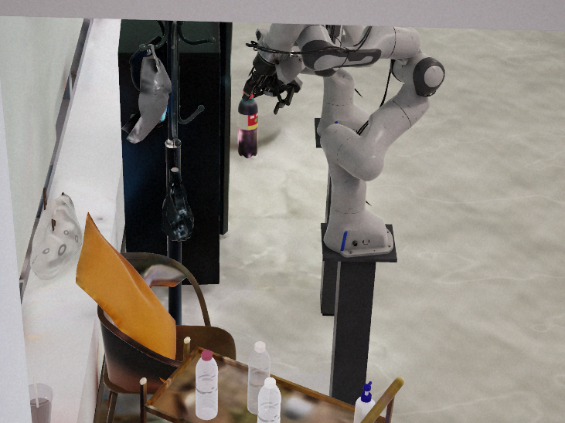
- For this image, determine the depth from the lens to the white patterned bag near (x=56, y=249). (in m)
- 4.68 m
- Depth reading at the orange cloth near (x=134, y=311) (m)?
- 4.18 m
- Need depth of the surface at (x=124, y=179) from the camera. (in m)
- 5.10 m
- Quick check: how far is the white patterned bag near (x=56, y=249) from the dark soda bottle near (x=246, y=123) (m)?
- 0.99 m
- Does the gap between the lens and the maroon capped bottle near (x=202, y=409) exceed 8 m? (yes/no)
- no
